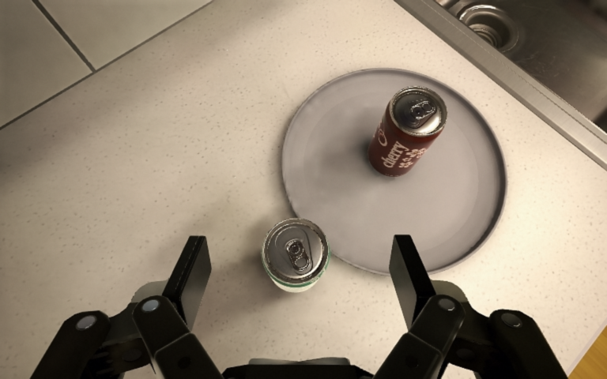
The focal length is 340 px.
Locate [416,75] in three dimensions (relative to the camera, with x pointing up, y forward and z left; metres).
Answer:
(0.148, 0.443, -0.146)

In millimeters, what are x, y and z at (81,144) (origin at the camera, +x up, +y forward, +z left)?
(55, 416, 269)

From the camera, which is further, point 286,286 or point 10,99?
point 10,99

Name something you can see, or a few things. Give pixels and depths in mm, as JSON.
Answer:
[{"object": "green soda can", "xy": [294, 256], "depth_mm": 275}]

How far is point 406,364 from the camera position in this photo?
0.091 metres

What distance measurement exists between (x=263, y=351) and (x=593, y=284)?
0.365 metres

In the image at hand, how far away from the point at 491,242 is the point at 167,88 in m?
0.438

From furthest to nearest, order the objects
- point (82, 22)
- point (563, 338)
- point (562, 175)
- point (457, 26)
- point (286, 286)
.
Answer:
point (457, 26) → point (562, 175) → point (82, 22) → point (563, 338) → point (286, 286)

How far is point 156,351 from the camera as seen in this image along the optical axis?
0.325 feet

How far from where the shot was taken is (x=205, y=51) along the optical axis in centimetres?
46.6

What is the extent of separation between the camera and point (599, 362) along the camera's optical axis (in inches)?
44.96

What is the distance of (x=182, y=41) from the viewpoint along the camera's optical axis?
0.471 metres

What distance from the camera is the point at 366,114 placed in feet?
1.436

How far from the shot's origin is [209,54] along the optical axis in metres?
0.465

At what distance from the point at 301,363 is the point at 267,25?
480mm

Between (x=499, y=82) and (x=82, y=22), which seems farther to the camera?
(x=499, y=82)

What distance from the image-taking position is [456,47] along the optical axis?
478 mm

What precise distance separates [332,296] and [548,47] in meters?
0.644
